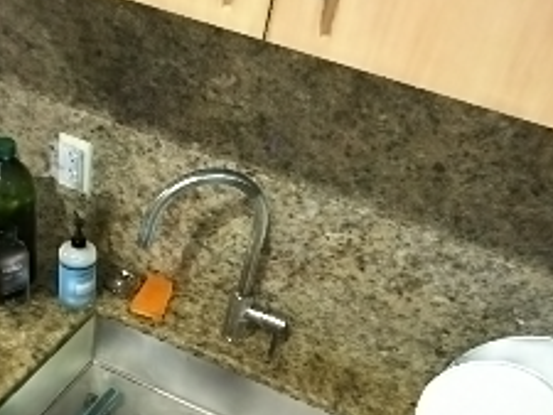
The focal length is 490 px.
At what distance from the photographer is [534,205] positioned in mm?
743

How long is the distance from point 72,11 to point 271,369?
0.712 meters

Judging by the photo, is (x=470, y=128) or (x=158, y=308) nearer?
(x=470, y=128)

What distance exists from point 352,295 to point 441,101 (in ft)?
1.206

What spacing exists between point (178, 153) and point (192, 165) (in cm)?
3.4

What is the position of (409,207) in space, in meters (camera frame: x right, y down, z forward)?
(0.208, 0.002, 0.799)

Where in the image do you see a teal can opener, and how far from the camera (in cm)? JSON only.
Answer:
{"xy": [94, 413], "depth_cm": 83.9}

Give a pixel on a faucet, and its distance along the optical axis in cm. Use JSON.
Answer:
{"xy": [232, 178], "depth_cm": 74.2}

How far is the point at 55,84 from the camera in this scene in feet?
2.937

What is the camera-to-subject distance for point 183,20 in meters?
0.780

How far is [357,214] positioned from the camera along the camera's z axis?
0.829 meters

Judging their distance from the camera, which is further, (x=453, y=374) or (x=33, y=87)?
(x=33, y=87)

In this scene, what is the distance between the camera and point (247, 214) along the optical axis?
2.922 ft

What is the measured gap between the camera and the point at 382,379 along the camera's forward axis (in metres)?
0.939

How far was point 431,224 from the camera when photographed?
80.0 cm

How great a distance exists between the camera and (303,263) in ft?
2.948

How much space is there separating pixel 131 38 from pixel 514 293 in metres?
0.748

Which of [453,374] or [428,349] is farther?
[428,349]

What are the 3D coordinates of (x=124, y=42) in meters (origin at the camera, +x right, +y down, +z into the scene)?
(-0.256, -0.272, 0.823)
